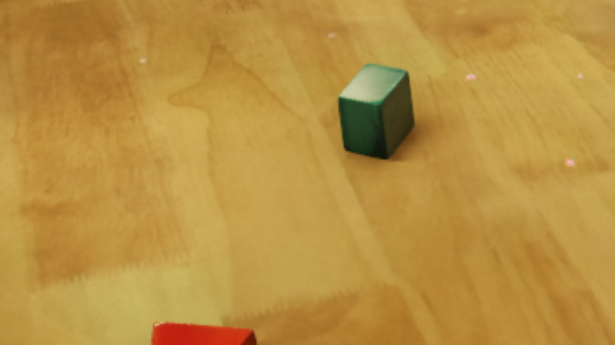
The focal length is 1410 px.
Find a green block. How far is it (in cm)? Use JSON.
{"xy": [374, 120], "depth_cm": 68.0}
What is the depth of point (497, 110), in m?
0.726
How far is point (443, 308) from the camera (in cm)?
59.5
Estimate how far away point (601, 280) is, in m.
0.606
